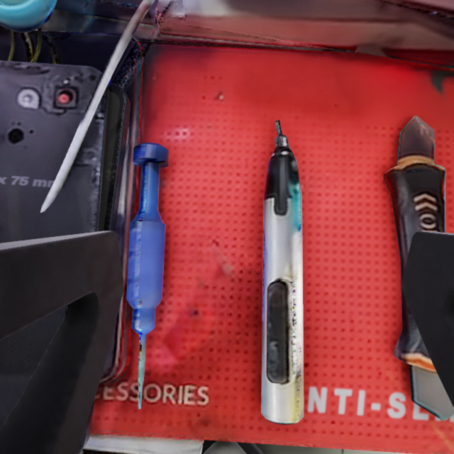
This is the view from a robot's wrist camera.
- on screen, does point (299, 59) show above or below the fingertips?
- above
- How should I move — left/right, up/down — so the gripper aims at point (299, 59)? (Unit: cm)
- 3 centimeters right and 4 centimeters up
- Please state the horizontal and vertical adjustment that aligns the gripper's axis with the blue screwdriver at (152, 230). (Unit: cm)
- 4 centimeters left and 3 centimeters down
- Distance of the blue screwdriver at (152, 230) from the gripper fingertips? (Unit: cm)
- 9 centimeters
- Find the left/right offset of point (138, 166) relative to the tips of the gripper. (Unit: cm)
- 5 centimeters left
